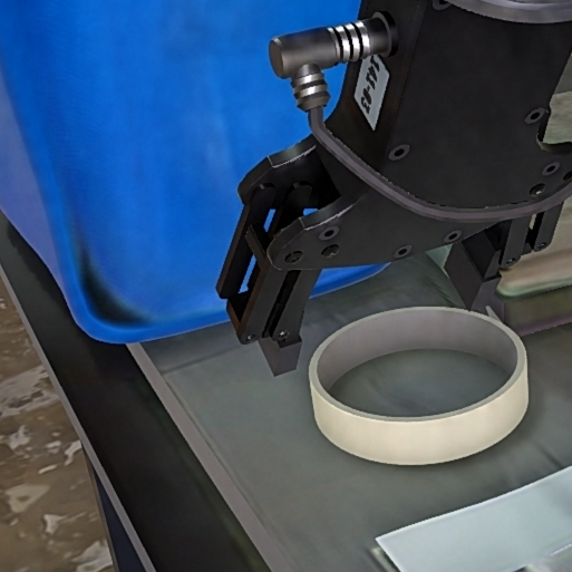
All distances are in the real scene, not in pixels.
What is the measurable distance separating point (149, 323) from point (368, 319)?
0.317 ft

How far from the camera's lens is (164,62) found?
0.441 meters

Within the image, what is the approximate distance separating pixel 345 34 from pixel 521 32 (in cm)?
3.8

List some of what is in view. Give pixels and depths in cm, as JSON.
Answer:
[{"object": "cream masking tape roll", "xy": [405, 445], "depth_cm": 40.5}]

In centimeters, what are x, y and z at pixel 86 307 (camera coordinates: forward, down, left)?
(49.1, 0.9, 8.6)

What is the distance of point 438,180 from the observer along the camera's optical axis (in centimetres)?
26.9

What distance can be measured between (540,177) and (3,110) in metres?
0.284

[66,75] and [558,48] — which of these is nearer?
[558,48]

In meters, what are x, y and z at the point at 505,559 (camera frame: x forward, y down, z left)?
(0.353, 0.085, -0.069)

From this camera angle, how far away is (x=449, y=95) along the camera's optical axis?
0.791 ft

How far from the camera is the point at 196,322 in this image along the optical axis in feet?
1.655

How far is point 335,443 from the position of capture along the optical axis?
425 millimetres

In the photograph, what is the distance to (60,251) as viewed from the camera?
48.9 centimetres

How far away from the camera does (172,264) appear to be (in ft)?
1.580

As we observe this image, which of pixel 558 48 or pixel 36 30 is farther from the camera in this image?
pixel 36 30

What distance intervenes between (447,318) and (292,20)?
5.37 inches

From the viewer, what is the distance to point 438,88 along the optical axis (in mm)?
237
